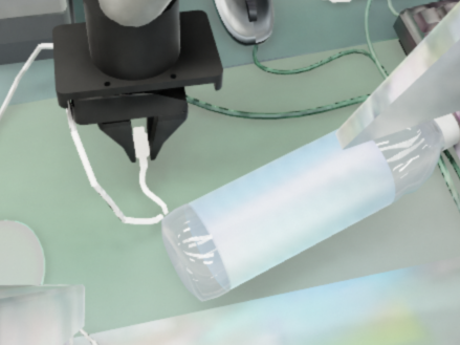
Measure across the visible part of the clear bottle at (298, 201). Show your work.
Real size ≈ 20.4 cm
Edges: (172, 264), (442, 130)
Apparent size = sqrt((442 - 172)^2 + (264 - 130)^2) = 301 px
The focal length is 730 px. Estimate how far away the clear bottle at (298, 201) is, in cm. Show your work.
Distance from the camera = focal length * real size / apparent size = 730 * 20.4 / 301 = 49.5 cm
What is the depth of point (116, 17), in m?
0.403
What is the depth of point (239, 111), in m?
0.550
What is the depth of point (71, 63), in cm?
45.1
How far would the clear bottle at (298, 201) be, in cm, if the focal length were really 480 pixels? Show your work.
Distance from the camera = focal length * real size / apparent size = 480 * 20.4 / 301 = 32.5 cm
